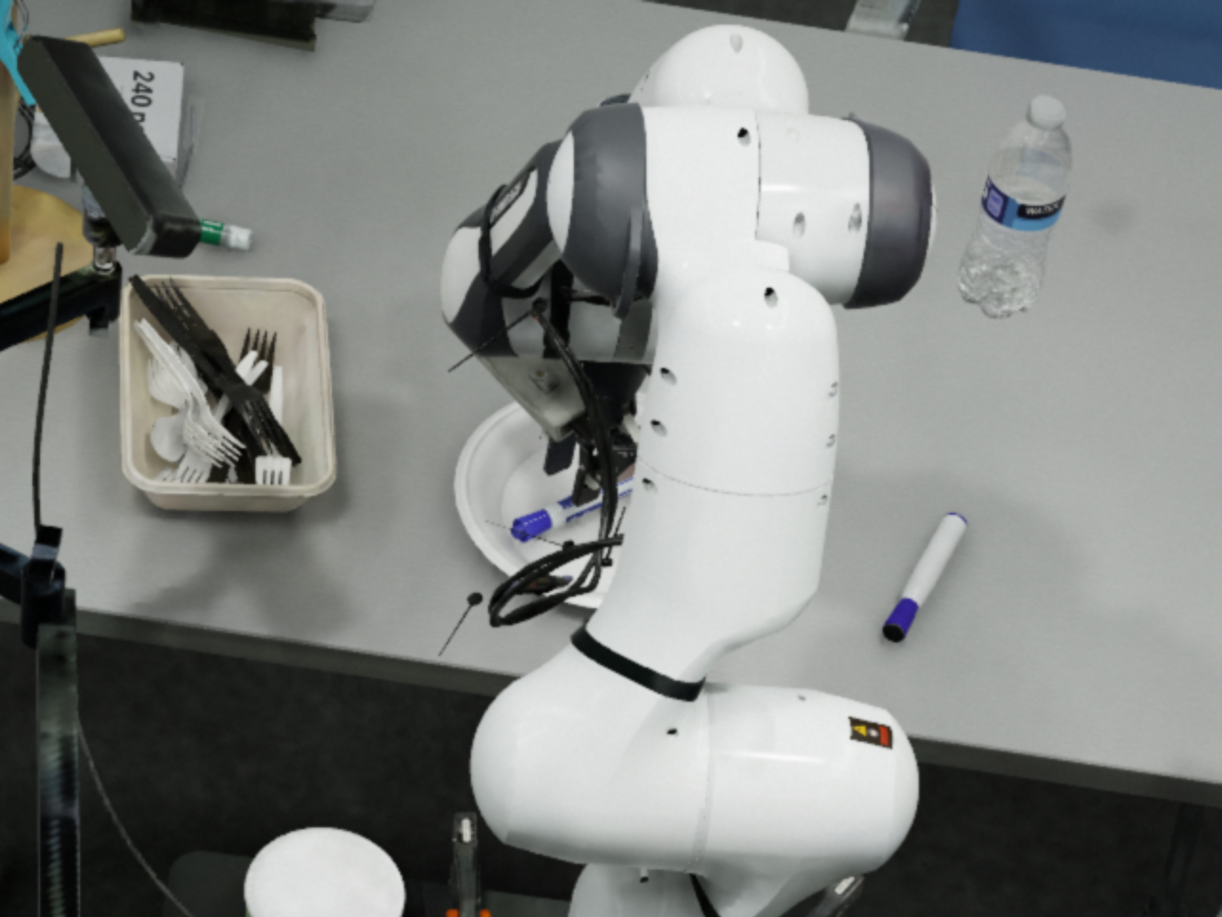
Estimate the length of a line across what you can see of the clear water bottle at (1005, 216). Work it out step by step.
Physical size ≈ 6.0 cm
Opposite edges: (977, 208), (1053, 230)
Apparent size = √((1053 - 977)² + (230 - 208)²) = 79 px
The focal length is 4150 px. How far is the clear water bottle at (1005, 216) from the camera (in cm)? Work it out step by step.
Depth = focal length × physical size / apparent size = 4150 × 6.0 / 79 = 315.2 cm
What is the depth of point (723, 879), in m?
2.372
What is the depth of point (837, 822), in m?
2.339
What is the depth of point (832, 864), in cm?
235.9
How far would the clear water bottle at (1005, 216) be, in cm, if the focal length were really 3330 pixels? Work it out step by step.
Depth = focal length × physical size / apparent size = 3330 × 6.0 / 79 = 252.9 cm
